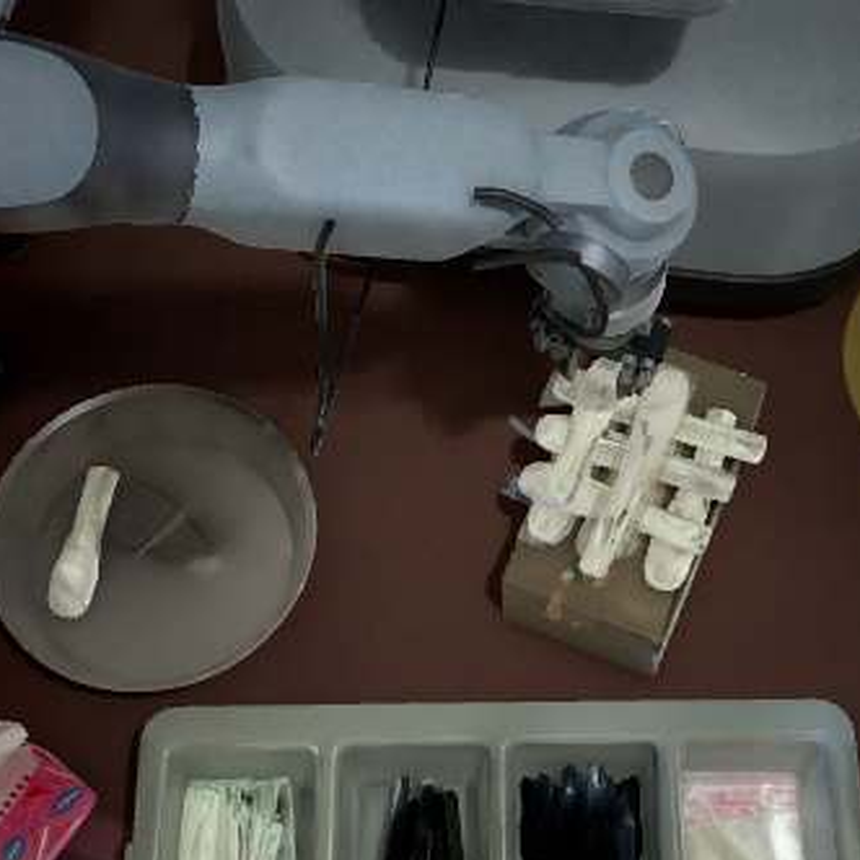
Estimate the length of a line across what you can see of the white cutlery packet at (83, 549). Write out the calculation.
Actual size ≈ 12.7 cm
Edge pixels: (61, 616), (110, 469)
Size in the image = sqrt((110 - 61)^2 + (616 - 469)^2) = 155 px
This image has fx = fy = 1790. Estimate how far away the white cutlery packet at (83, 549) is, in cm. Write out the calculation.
Depth = focal length * actual size / size in the image = 1790 * 12.7 / 155 = 146.7 cm
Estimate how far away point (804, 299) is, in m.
1.454
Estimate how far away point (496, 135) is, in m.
0.931
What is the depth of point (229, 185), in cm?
88.5
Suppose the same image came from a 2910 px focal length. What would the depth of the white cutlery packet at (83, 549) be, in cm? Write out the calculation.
Depth = focal length * actual size / size in the image = 2910 * 12.7 / 155 = 238.4 cm
